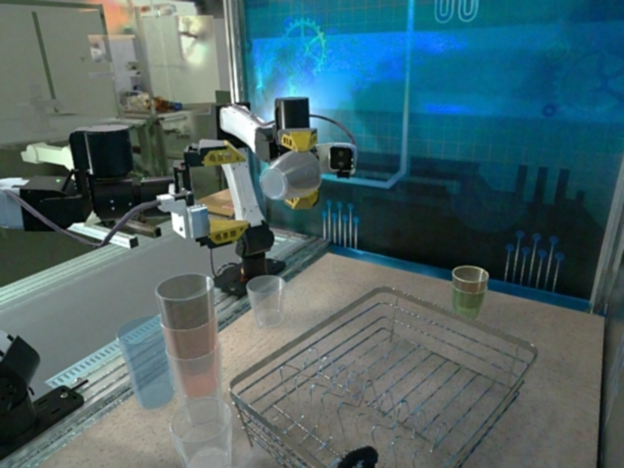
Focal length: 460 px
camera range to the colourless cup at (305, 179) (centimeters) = 67.8
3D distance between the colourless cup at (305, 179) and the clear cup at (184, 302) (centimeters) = 24.8
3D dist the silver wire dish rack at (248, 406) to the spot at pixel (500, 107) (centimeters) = 84.7
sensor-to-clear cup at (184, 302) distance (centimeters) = 63.4
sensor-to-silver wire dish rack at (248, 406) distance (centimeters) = 61.8
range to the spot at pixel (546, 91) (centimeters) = 98.0
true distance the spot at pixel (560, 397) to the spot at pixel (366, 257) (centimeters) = 68.3
